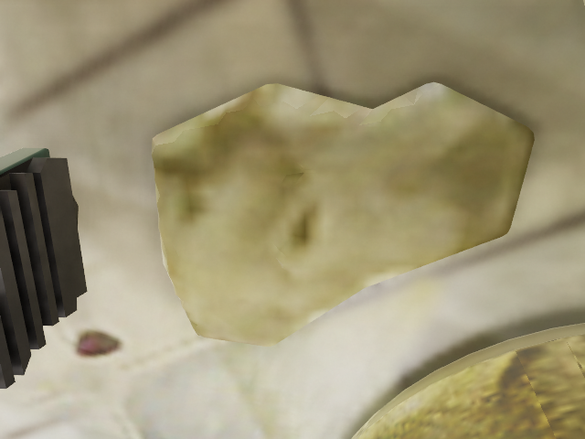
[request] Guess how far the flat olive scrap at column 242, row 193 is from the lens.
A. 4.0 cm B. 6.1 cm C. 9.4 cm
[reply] C
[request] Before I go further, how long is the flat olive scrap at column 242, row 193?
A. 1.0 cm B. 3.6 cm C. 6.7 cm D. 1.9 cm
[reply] C
